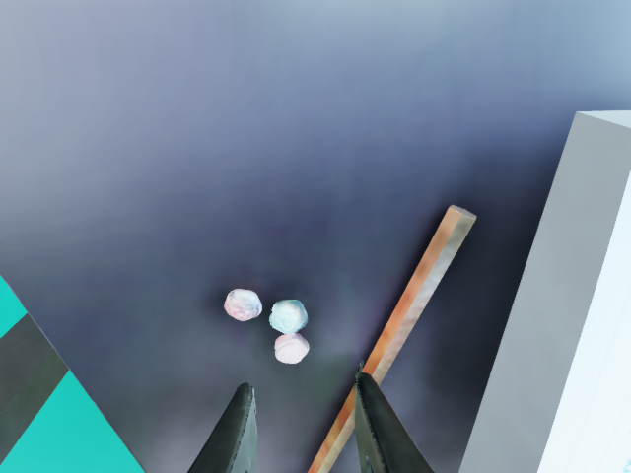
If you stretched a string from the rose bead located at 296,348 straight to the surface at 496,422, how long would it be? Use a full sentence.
The actual distance between the rose bead located at 296,348 and the surface at 496,422 is close to 5.3 centimetres.
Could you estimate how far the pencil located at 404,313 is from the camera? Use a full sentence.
Relative to the camera, the pencil located at 404,313 sits at a depth of 9.4 centimetres.
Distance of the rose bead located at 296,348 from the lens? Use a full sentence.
The rose bead located at 296,348 is at a depth of 9.7 centimetres.
